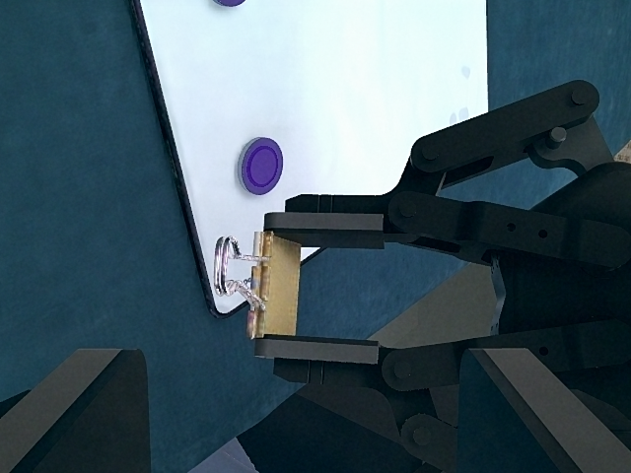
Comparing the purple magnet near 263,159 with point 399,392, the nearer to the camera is point 399,392.
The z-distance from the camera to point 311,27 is 38.6 centimetres.
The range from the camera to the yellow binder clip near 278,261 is 22.3 centimetres.
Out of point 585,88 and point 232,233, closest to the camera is point 585,88.
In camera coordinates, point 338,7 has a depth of 40.0 centimetres.
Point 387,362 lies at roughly 20.4 centimetres from the camera.
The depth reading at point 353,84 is 42.5 centimetres.
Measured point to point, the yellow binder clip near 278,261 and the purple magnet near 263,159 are 15.7 centimetres apart.
